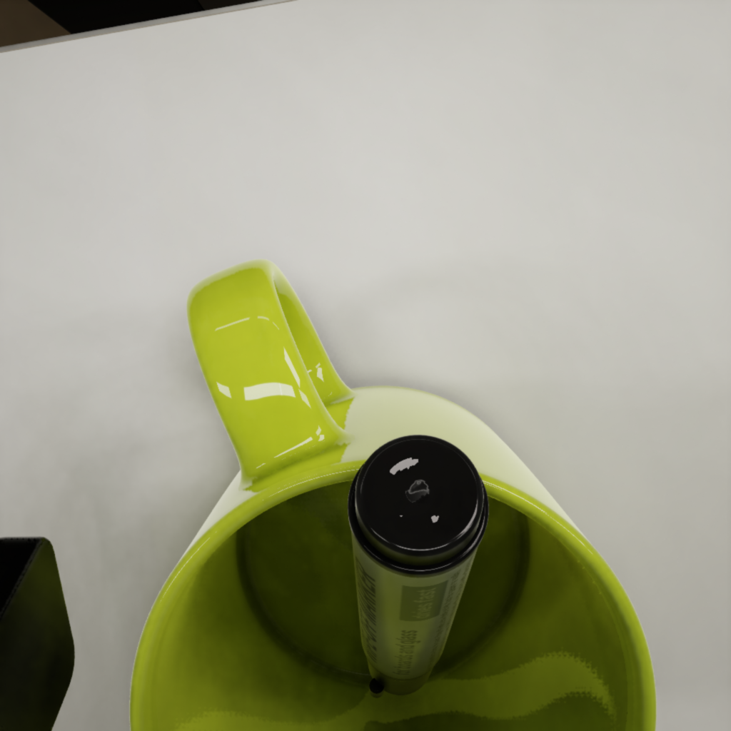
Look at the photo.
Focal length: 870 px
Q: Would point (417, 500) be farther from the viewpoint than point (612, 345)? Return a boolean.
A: False
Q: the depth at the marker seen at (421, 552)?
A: In this image, the depth of the marker seen at (421, 552) is roughly 108 mm.
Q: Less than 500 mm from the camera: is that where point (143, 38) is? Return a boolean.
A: True
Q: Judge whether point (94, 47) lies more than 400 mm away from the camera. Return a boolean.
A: False
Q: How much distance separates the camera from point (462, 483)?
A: In this image, the depth of point (462, 483) is roughly 112 mm.
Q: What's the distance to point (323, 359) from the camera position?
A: The range from the camera to point (323, 359) is 207 mm.
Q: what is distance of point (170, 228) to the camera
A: The distance from the camera to point (170, 228) is 223 mm.
